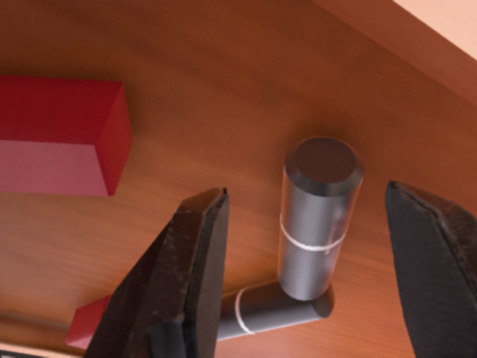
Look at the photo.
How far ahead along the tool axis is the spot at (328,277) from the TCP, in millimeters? Approximately 13 mm
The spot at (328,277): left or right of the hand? Right
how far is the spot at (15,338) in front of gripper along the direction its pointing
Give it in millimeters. Approximately 58 mm
